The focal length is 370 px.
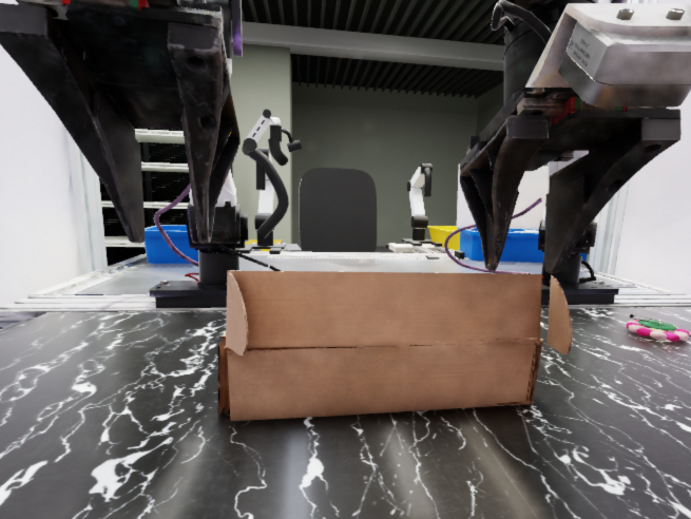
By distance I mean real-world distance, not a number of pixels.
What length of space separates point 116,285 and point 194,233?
27.9 cm

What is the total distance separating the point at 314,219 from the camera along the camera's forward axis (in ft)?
6.97

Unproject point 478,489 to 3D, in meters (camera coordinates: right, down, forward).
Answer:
(0.083, 0.143, 0.223)

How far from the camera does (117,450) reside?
10.16 inches

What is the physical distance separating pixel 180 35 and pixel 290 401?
249 mm

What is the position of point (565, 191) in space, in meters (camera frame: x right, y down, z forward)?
(0.160, -0.049, 0.263)

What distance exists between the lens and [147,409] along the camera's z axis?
0.31 metres

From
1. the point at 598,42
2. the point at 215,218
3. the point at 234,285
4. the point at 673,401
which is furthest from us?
the point at 215,218

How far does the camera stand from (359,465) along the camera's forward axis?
0.800ft

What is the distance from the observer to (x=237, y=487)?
225 mm

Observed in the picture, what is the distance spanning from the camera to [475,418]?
11.78 inches

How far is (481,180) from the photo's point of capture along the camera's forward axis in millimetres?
272

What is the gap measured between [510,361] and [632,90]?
224 mm

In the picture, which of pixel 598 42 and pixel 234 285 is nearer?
pixel 598 42

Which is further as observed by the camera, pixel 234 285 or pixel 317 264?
pixel 317 264

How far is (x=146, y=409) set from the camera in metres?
0.31

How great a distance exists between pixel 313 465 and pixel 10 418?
0.25m

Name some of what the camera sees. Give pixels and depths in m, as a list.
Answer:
- open brown cardboard box (388, 318): 0.296 m
